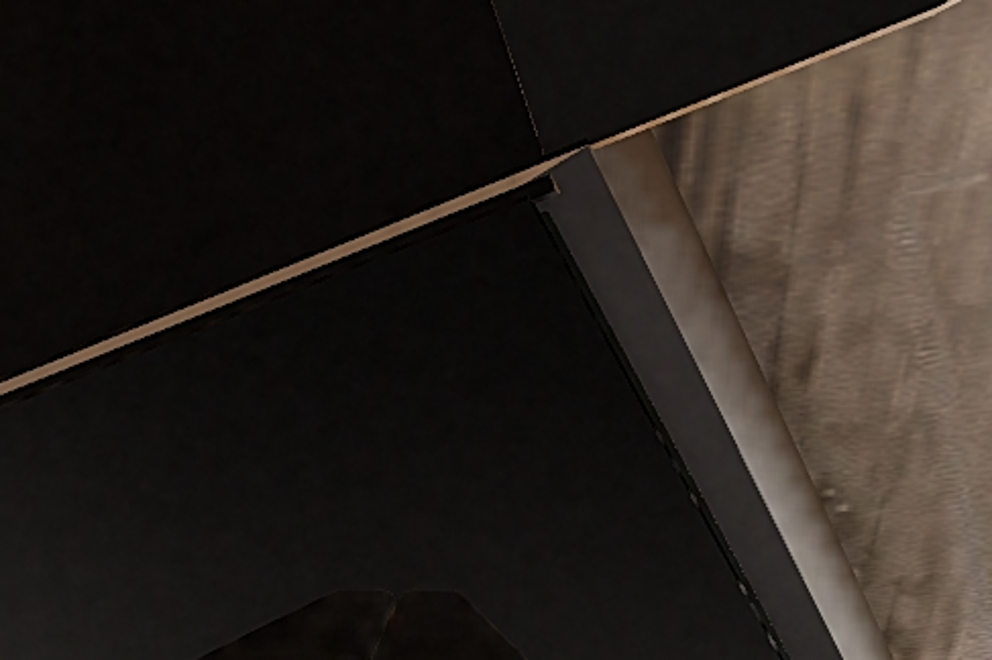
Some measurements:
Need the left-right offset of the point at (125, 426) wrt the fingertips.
left: 0.029 m
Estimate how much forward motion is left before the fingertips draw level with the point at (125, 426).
approx. 0.030 m
